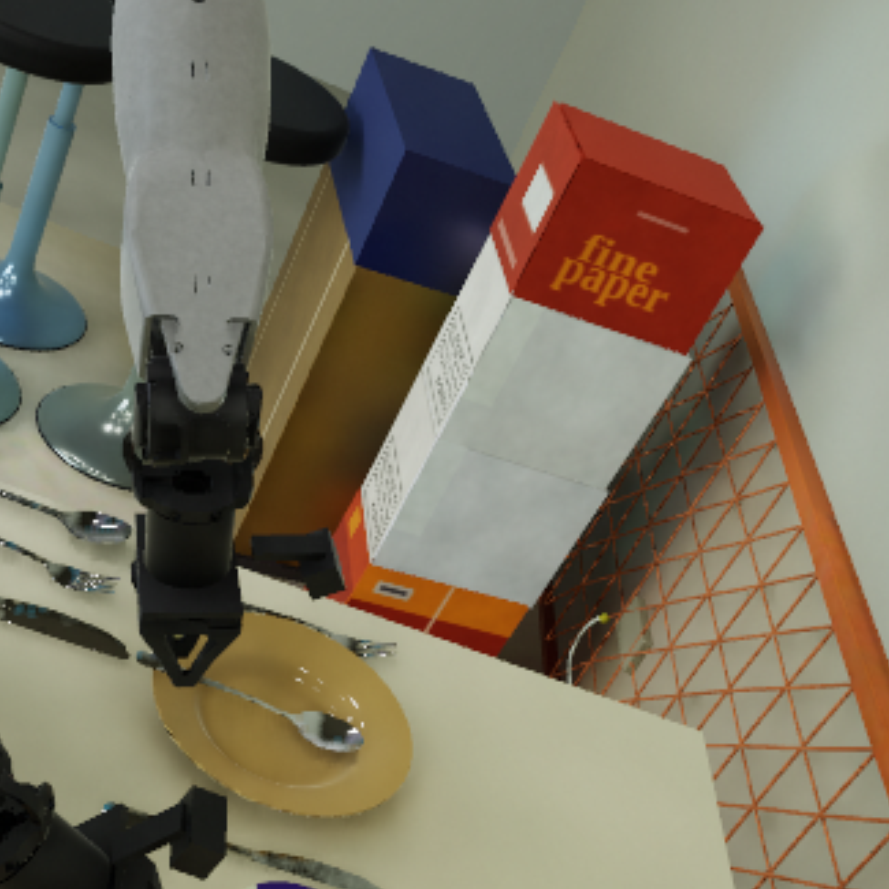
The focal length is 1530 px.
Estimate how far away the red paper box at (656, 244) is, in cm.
217.4
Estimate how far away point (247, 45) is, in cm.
98.2
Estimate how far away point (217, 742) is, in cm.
120.7
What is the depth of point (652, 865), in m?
1.30
